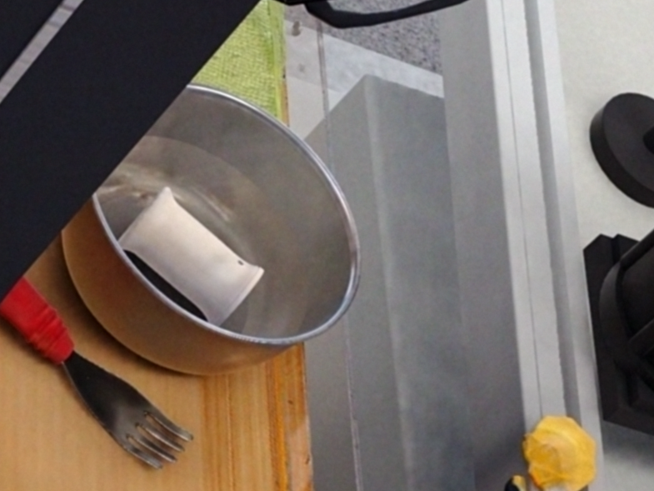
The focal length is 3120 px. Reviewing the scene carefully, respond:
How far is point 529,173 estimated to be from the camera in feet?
4.519

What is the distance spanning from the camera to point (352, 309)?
163.0 centimetres

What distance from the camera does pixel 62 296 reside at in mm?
1184

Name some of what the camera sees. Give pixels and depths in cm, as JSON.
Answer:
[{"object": "white salt shaker", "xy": [227, 274], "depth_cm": 119.6}, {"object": "fork", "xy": [102, 392], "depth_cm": 116.4}]

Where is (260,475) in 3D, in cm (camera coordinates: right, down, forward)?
(-2.5, 8.8, 118.8)

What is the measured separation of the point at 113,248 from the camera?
1.142 meters

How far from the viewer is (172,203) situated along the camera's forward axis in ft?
3.932

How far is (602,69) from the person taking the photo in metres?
1.514

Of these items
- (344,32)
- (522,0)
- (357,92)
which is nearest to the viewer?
(522,0)

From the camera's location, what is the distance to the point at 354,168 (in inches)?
65.65

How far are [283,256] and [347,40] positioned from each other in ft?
3.333

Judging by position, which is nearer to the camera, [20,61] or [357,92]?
[20,61]

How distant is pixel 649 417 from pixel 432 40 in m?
1.008

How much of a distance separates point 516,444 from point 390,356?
0.298 m

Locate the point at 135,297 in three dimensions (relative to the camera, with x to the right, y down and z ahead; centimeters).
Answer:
(-7.1, 1.9, 115.0)

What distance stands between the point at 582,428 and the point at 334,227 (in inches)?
6.19

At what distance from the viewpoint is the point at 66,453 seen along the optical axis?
1.142 m

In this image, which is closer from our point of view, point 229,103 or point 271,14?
point 229,103
